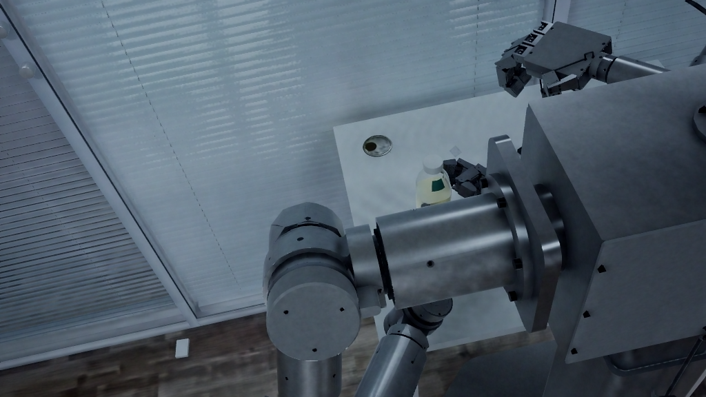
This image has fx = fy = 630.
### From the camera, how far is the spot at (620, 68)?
94.4 cm

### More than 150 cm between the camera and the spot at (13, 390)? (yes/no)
yes

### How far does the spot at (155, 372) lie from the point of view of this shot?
201.2 cm

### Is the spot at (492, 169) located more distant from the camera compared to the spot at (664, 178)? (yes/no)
yes

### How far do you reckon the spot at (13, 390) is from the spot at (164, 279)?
67.6 cm

